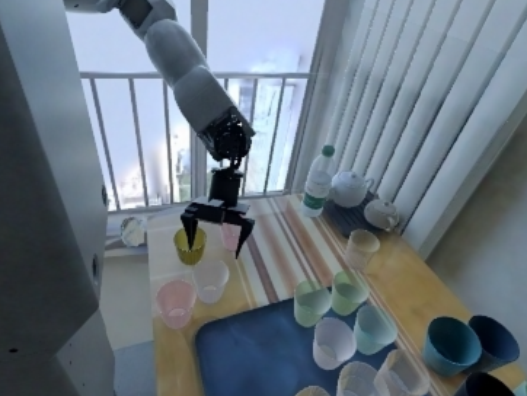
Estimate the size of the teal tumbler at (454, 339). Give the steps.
Physical size ~ 10.9 cm
Edges: (423, 359), (473, 329)
Size in pixels = sqrt((473 - 423)**2 + (359 - 329)**2) = 58 px
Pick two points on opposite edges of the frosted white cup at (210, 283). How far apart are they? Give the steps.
Physical size ~ 8.7 cm
Edges: (210, 259), (210, 303)
Size in pixels = 303 - 259 = 44 px
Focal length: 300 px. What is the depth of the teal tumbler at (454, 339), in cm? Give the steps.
Depth = focal length * physical size / size in pixels = 300 * 10.9 / 58 = 56.4 cm
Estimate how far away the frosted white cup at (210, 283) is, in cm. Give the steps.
Depth = focal length * physical size / size in pixels = 300 * 8.7 / 44 = 59.3 cm
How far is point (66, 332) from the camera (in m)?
0.323
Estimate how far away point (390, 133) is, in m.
0.906
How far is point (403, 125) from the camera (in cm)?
85.7
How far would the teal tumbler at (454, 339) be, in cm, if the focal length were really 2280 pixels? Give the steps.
Depth = focal length * physical size / size in pixels = 2280 * 10.9 / 58 = 428.5 cm
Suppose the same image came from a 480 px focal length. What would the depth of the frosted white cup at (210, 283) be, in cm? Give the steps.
Depth = focal length * physical size / size in pixels = 480 * 8.7 / 44 = 94.9 cm
